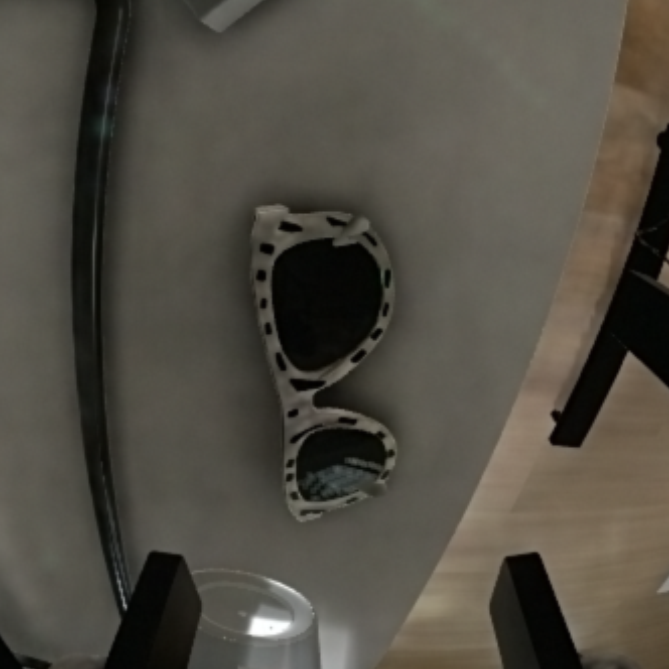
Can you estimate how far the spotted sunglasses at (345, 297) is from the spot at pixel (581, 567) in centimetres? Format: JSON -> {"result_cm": 136.2}
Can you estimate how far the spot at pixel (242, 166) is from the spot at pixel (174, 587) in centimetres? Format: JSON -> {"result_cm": 11.6}
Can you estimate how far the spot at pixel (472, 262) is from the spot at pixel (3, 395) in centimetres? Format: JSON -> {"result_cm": 20.6}
